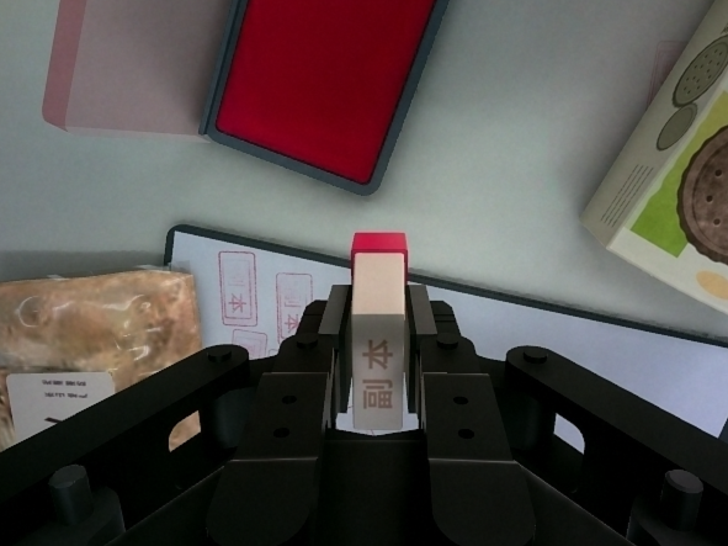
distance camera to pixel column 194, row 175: 0.248m.
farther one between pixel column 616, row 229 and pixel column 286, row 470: Pixel column 616, row 229.
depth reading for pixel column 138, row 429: 0.092m.
